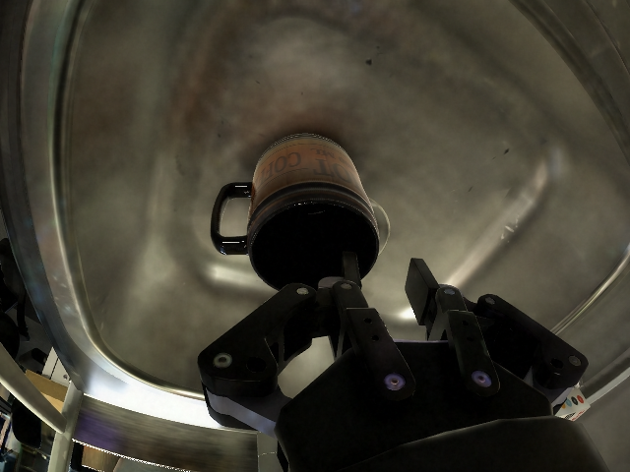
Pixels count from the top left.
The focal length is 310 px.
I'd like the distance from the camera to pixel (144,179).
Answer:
Approximately 21.1 cm.
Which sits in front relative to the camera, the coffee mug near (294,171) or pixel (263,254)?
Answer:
The coffee mug near (294,171).
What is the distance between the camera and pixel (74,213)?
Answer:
Approximately 11.7 cm.
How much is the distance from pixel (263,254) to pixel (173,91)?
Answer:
Approximately 14.2 cm.
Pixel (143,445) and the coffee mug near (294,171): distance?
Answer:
Approximately 35.4 cm.
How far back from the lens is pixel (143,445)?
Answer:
Approximately 26.1 cm.
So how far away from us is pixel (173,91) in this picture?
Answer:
Approximately 19.1 cm.
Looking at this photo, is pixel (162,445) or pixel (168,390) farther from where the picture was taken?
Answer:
Pixel (162,445).
